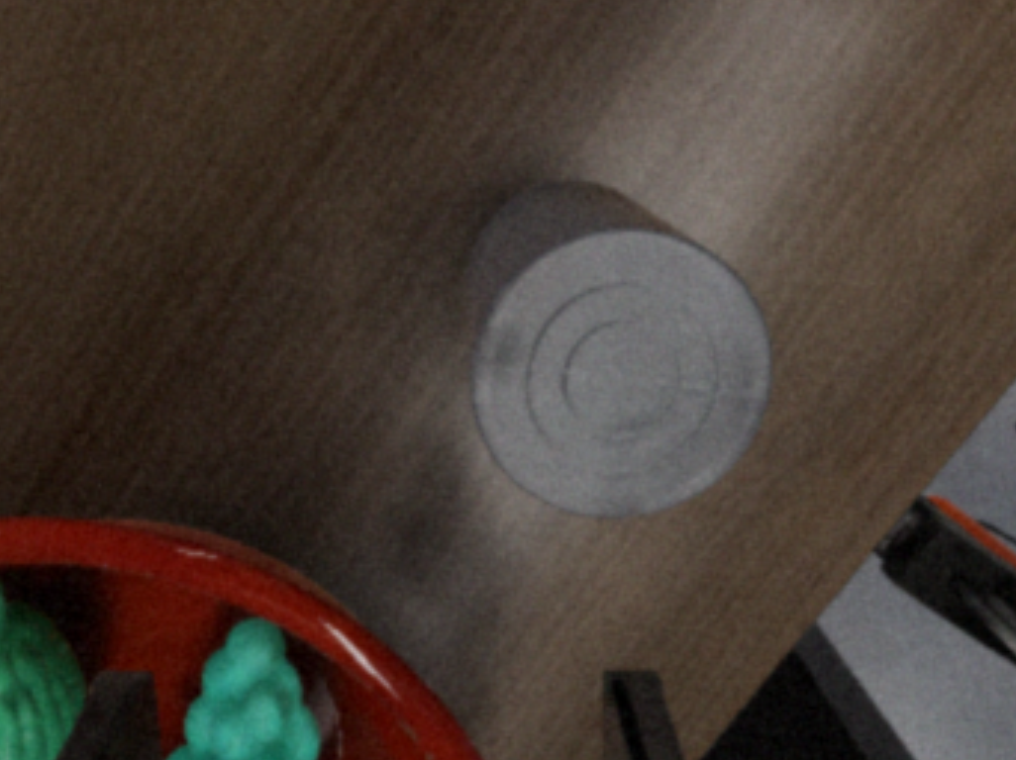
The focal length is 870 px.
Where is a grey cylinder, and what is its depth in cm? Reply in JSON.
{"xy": [625, 328], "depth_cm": 12.1}
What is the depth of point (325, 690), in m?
0.196
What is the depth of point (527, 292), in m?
0.119
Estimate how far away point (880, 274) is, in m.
0.181
